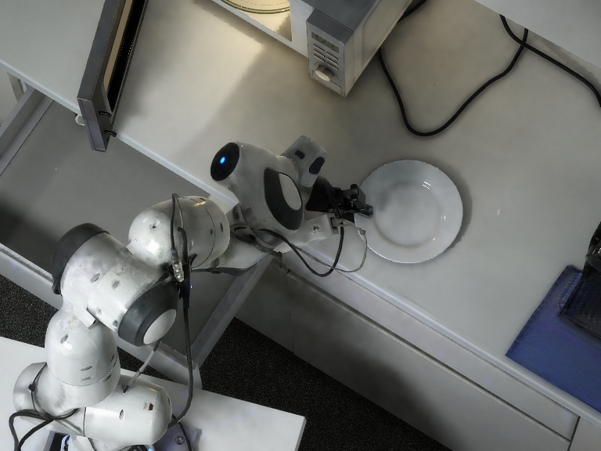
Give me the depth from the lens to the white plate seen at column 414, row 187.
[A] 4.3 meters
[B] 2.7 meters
[A]

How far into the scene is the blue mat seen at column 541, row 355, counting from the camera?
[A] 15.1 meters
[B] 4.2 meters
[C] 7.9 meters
[B]

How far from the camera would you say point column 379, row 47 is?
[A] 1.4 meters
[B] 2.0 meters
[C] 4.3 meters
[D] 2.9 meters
[C]

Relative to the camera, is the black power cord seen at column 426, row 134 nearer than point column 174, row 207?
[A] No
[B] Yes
[A]

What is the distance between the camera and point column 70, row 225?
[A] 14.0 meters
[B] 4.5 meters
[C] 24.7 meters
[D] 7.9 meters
[B]

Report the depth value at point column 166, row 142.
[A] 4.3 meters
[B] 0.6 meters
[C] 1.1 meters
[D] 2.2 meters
[A]

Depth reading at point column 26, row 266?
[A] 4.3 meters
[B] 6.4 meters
[A]

